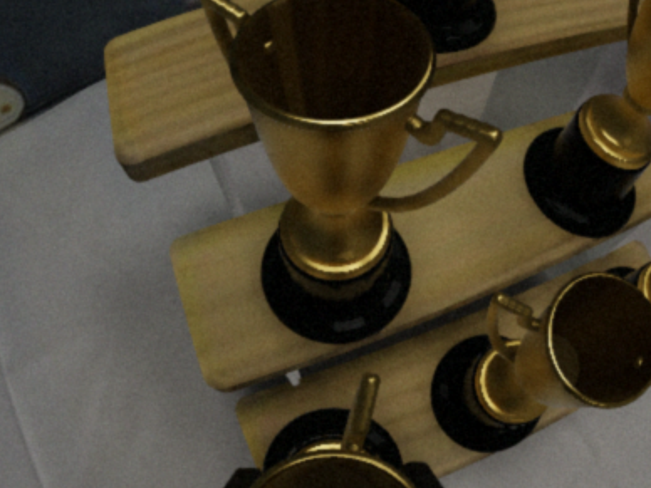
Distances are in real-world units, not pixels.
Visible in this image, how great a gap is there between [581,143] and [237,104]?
106 mm

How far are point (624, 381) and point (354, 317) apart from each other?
3.10 inches

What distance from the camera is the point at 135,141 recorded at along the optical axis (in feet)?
0.413

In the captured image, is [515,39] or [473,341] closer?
[515,39]

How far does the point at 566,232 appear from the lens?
0.161 meters

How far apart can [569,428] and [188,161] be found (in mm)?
224

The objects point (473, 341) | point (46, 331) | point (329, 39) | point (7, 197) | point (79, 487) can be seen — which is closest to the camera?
point (329, 39)

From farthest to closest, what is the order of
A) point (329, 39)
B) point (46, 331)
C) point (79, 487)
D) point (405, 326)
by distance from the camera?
point (46, 331) → point (79, 487) → point (405, 326) → point (329, 39)

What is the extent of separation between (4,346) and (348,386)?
0.686 feet

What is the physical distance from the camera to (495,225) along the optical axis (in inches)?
6.41

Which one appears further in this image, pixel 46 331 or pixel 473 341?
pixel 46 331

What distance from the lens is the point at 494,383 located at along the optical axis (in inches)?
5.85

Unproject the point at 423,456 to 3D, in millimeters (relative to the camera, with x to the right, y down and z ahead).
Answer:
(37, 81, 175)

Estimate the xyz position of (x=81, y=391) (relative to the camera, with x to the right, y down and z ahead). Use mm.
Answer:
(-132, 81, 238)

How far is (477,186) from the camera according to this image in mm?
169

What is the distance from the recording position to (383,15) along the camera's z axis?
7.8 centimetres

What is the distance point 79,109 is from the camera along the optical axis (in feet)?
1.041

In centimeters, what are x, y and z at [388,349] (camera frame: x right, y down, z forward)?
(2.5, 4.2, 19.2)

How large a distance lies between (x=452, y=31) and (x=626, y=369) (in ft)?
0.347

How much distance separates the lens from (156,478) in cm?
22.1

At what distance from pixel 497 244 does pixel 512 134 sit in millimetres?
48

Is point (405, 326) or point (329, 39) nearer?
point (329, 39)

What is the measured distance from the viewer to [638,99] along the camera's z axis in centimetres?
11.8
